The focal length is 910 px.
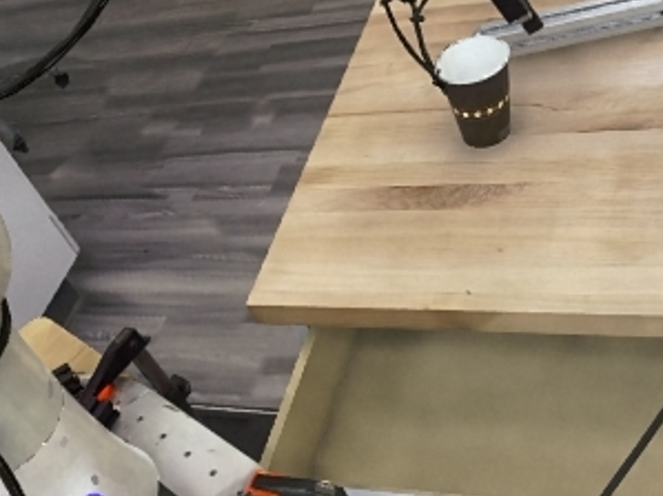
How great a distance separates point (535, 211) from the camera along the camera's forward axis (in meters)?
1.033

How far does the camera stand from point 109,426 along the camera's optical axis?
0.924 m

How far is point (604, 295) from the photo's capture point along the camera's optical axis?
919mm

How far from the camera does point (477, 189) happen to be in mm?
1087

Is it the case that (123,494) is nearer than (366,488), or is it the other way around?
(123,494)

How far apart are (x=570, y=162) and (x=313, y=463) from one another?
18.34 inches

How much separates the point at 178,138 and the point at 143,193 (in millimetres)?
253

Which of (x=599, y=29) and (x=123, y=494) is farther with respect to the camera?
(x=599, y=29)

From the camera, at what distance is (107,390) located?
95.3 centimetres

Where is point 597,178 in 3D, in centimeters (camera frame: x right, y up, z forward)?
(30.2, 7.8, 104.0)

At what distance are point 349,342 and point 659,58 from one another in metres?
0.524

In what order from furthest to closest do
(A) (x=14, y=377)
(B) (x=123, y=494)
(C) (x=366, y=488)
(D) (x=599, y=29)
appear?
(D) (x=599, y=29)
(C) (x=366, y=488)
(B) (x=123, y=494)
(A) (x=14, y=377)

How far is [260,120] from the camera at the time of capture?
9.575 ft

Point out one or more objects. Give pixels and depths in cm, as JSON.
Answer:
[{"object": "paper cup", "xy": [477, 89], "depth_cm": 106.7}]

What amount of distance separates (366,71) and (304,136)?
4.832 ft

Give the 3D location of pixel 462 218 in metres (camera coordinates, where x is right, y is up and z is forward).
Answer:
(0.151, 0.033, 1.061)

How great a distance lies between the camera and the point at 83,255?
2.709m

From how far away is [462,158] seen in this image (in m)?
1.135
